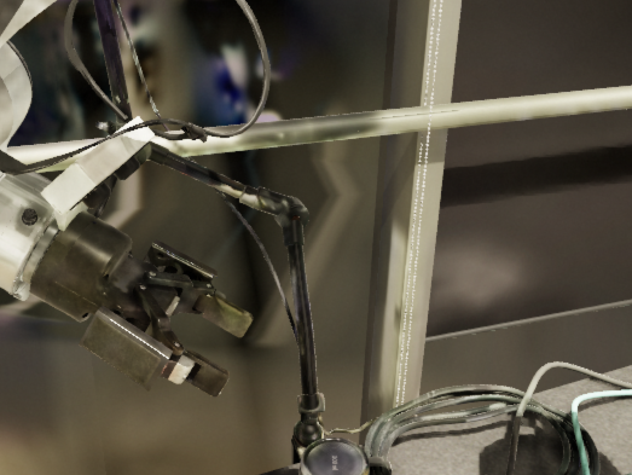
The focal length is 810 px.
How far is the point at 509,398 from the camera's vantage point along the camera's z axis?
824 mm

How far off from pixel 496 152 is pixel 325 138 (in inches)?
16.06

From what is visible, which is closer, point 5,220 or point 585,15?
point 5,220

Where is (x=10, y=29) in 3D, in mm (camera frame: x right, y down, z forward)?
(-157, -106, 402)

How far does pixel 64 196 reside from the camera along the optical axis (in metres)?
0.531

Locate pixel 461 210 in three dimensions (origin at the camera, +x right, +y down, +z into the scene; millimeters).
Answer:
(256, -48, 1442)

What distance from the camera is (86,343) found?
1.827 feet

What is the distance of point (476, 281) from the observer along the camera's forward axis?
152.9 cm

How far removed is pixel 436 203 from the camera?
1.319 meters

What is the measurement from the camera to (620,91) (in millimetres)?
1287

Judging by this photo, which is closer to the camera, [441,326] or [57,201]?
[57,201]

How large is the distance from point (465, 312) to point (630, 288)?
0.379 m

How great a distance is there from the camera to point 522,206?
148.7 centimetres

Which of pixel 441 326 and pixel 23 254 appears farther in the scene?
pixel 441 326

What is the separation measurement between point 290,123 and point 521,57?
0.461 m

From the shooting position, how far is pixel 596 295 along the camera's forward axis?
1.659 metres

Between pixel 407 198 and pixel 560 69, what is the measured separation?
13.87 inches

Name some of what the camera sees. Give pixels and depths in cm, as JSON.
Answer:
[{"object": "cable coil", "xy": [384, 430], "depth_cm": 78.6}]
